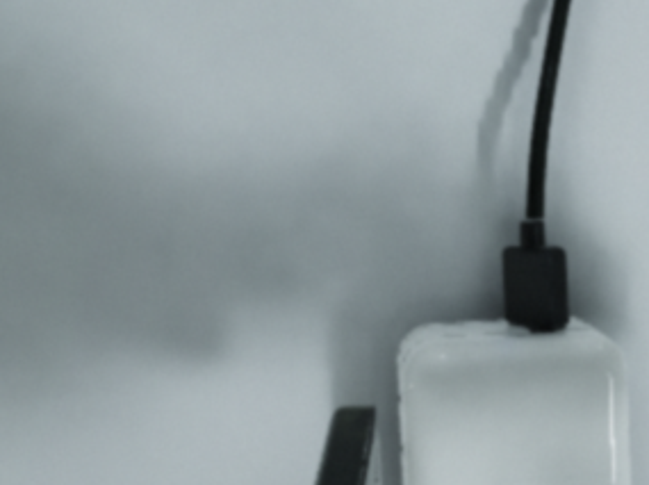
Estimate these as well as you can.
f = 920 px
how far the black cable located at [538, 162] from pixel [520, 297]
Tell me briefly.
Answer:
3 centimeters or so.
What is the depth value of pixel [244, 112]? Tell me briefly.
Answer:
It's roughly 20 centimeters from the lens.
Range to pixel [538, 48]? Tell me briefly.
Answer:
About 20 centimeters.
distance from camera to the black cable located at [538, 162]? Tell me briefly.
Answer:
Roughly 19 centimeters from the viewpoint.
Please report the distance between the lens and pixel [392, 356]. Tell me briefly.
Answer:
Close to 21 centimeters.
Is pixel [212, 365] nearer than 49 centimeters to the camera or not?
Answer:
yes
Work out how far pixel [372, 351] is from the camera's viewpoint. Tell me briefly.
Answer:
It's about 21 centimeters away.
